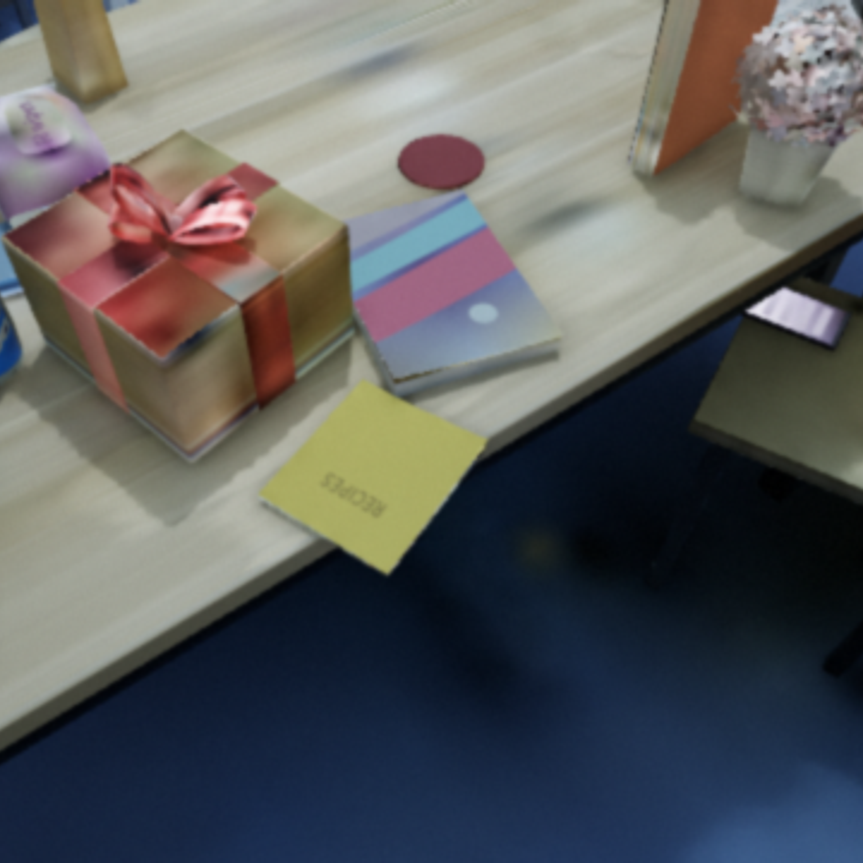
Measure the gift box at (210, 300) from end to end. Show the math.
Physical span ≈ 21.8 cm
Opposite edges: (108, 169), (281, 392)
Apparent span = √((281 − 108)² + (392 − 169)²) = 282 px
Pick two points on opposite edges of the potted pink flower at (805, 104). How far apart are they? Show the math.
Physical span ≈ 11.9 cm
Opposite edges: (745, 50), (846, 141)
Apparent span = √((846 − 745)² + (141 − 50)²) = 136 px
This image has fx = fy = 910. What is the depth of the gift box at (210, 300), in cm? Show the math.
Distance from the camera = focal length × physical span / apparent span = 910 × 21.8 / 282 = 70.3 cm
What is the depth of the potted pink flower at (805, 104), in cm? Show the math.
Distance from the camera = focal length × physical span / apparent span = 910 × 11.9 / 136 = 79.6 cm
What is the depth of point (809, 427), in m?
1.089
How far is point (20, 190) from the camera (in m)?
0.854
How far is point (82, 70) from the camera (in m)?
1.007
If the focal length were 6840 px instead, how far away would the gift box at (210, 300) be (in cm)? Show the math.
Distance from the camera = focal length × physical span / apparent span = 6840 × 21.8 / 282 = 528.8 cm
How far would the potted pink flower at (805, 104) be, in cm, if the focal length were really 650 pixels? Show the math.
Distance from the camera = focal length × physical span / apparent span = 650 × 11.9 / 136 = 56.9 cm
